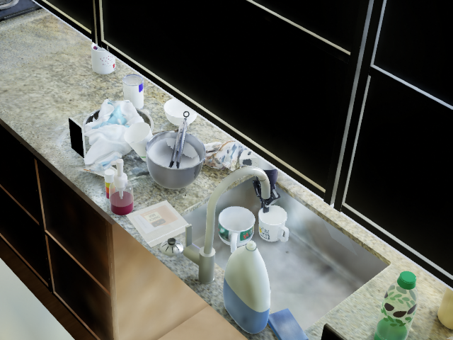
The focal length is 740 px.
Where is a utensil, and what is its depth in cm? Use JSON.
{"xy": [182, 123], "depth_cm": 237.1}
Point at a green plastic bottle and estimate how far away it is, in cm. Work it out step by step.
Position in the image: (394, 323)
Opposite edges: (382, 302), (415, 312)
Span in the image = √((415 − 382)² + (312 − 302)²) = 34 px
Physical span ≈ 8.2 cm
Distance = focal length × physical span / span in the image = 740 × 8.2 / 34 = 178.5 cm
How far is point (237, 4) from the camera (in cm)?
143.1
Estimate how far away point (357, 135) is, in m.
1.328
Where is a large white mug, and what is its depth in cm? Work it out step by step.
Position in the image: (233, 219)
Opposite edges: (219, 236), (253, 214)
Span in the image = √((253 − 219)² + (236 − 214)²) = 40 px
Physical span ≈ 13.2 cm
Distance = focal length × physical span / span in the image = 740 × 13.2 / 40 = 244.2 cm
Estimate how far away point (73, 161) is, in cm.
244.1
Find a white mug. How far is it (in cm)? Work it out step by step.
Position in the image: (276, 216)
Opposite edges: (259, 224), (285, 223)
Span in the image = √((285 − 259)² + (224 − 223)²) = 26 px
Physical span ≈ 8.5 cm
Distance = focal length × physical span / span in the image = 740 × 8.5 / 26 = 241.9 cm
